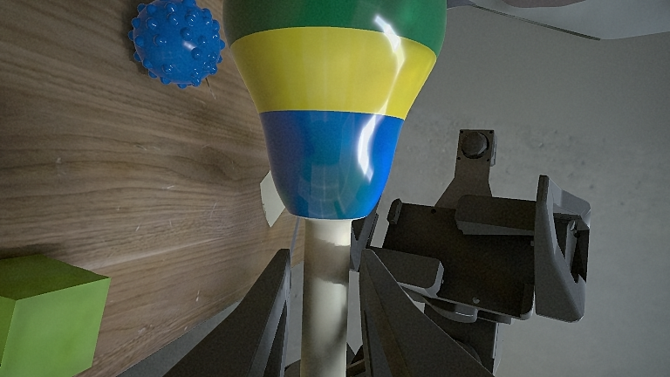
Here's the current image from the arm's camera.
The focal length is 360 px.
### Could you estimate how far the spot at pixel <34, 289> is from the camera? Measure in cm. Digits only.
17.8

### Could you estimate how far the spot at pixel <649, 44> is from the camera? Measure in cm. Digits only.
80.3

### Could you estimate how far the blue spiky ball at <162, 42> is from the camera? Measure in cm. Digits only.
23.0

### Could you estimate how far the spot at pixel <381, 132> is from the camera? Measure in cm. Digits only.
8.9

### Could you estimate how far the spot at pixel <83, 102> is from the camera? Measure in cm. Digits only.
22.9

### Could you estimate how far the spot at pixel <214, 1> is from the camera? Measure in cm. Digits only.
32.9

